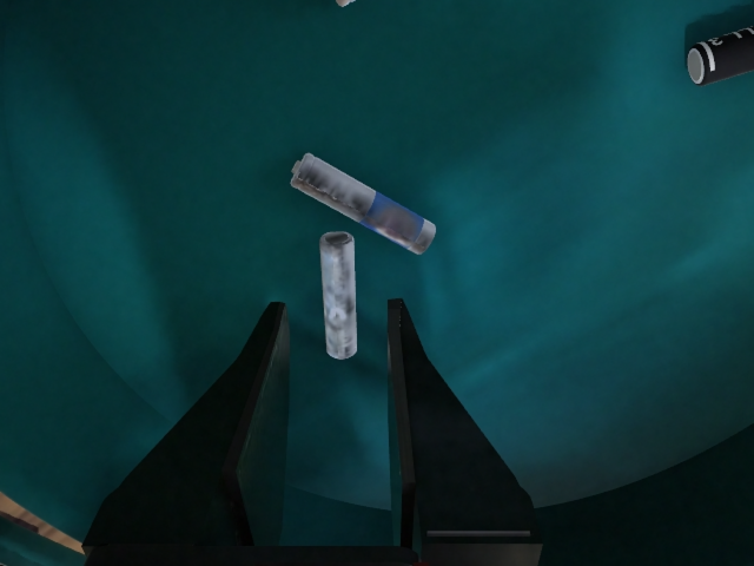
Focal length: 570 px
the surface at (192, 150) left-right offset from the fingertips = left: 0.040 m
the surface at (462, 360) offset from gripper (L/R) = right: 0.042 m
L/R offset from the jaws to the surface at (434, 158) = right: 0.027 m
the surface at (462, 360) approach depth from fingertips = 0.017 m
